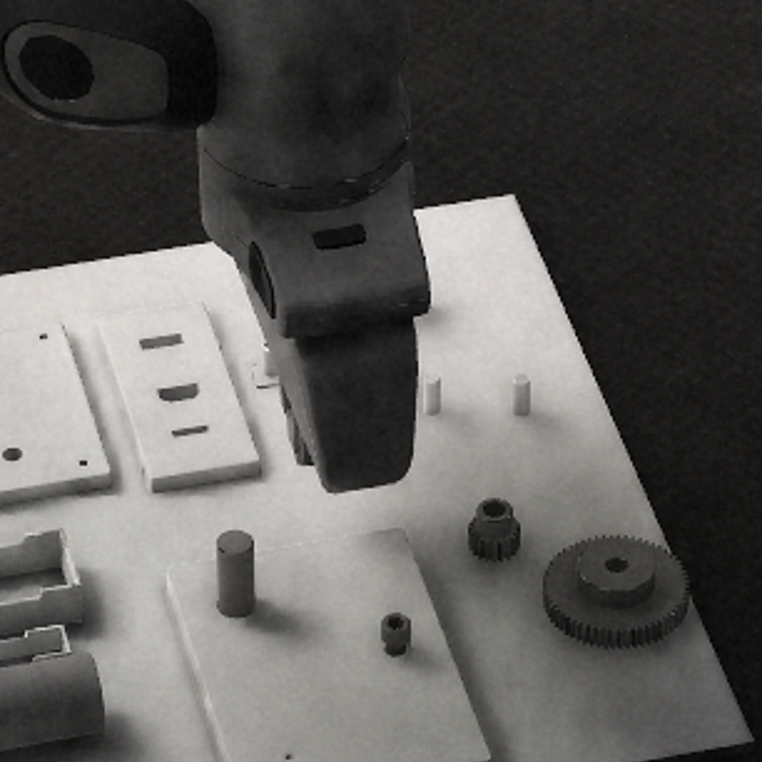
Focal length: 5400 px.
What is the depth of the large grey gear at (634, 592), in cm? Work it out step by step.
Physical size ≈ 6.2 cm
Endpoints: (543, 592), (689, 592)
Apparent size = 689 − 543 = 146 px
Distance = focal length × physical size / apparent size = 5400 × 6.2 / 146 = 229.3 cm
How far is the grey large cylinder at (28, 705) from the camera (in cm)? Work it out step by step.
Physical size ≈ 3.3 cm
Endpoints: (21, 665), (35, 744)
Apparent size = √((35 − 21)² + (744 − 665)²) = 80 px
Distance = focal length × physical size / apparent size = 5400 × 3.3 / 80 = 222.8 cm
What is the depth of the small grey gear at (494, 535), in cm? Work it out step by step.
Physical size ≈ 2.8 cm
Endpoints: (494, 498), (494, 562)
Apparent size = 562 − 498 = 64 px
Distance = focal length × physical size / apparent size = 5400 × 2.8 / 64 = 236.2 cm
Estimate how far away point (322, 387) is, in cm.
218.4
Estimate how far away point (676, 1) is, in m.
2.66
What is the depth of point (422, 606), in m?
2.29
